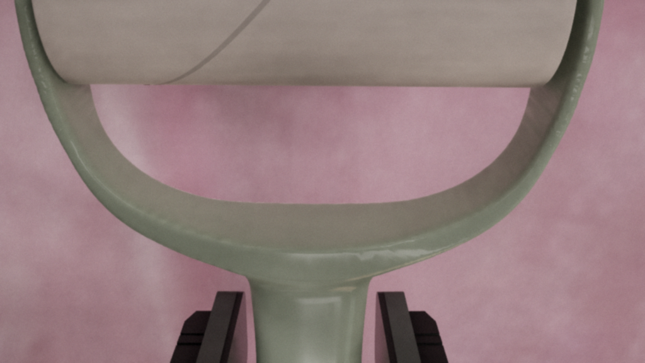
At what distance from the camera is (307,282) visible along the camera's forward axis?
157 mm

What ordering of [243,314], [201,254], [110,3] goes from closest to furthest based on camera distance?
[110,3] < [201,254] < [243,314]

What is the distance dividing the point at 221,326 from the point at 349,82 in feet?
0.207

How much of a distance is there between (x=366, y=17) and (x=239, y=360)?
0.088 m

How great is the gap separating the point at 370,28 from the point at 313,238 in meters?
0.047

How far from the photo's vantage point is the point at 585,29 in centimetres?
14.1

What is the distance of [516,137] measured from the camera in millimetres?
165

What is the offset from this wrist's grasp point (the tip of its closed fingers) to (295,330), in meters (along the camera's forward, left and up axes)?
(-0.022, 0.003, 0.006)

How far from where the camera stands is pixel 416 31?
137 mm

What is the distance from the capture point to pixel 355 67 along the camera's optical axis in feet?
0.474

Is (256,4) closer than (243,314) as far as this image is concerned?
Yes

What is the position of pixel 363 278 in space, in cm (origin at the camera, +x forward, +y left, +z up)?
(15.7, -0.9, -2.1)

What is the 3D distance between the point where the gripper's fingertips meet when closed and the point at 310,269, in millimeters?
36

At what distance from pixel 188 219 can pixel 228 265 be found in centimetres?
1.3

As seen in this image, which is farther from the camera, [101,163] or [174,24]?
[101,163]

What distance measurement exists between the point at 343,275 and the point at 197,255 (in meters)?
0.031

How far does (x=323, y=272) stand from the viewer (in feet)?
0.510

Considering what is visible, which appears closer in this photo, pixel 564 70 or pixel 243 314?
pixel 564 70

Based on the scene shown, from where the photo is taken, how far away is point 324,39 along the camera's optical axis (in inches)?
5.45

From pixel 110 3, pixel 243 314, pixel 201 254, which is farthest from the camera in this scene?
pixel 243 314

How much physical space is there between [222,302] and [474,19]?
3.55 inches

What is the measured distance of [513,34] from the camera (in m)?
0.138

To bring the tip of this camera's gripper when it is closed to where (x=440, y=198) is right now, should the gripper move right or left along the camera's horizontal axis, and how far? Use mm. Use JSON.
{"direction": "right", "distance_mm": 30}

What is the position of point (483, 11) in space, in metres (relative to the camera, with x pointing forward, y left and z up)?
(0.135, -0.030, 0.031)

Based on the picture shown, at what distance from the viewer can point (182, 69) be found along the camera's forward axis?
14.5 centimetres

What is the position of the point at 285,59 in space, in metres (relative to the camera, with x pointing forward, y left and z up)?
(0.142, 0.007, 0.024)
